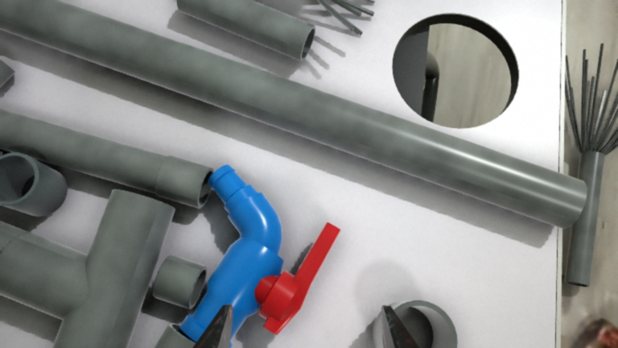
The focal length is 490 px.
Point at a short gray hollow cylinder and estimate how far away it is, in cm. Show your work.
Position in the image: (51, 185)
Endpoints: (22, 211), (38, 161)
Size in pixels = sqrt((38 - 22)^2 + (211 - 161)^2) = 52 px
Real size ≈ 2.7 cm
Distance from the camera = focal length * real size / size in pixels = 490 * 2.7 / 52 = 25.4 cm
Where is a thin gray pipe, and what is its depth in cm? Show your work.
Position in the image: (189, 183)
Endpoints: (97, 177), (108, 139)
Size in pixels = sqrt((108 - 97)^2 + (177 - 139)^2) = 40 px
Real size ≈ 2.0 cm
Distance from the camera = focal length * real size / size in pixels = 490 * 2.0 / 40 = 24.5 cm
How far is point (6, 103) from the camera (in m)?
0.279
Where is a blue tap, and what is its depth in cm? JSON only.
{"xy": [251, 280], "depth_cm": 22.7}
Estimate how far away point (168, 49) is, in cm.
25.9
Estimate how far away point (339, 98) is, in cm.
25.7
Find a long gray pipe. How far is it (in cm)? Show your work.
Position in the image: (554, 209)
Endpoints: (283, 129), (299, 82)
Size in pixels = sqrt((299 - 283)^2 + (129 - 82)^2) = 50 px
Real size ≈ 2.6 cm
Distance from the camera = focal length * real size / size in pixels = 490 * 2.6 / 50 = 25.5 cm
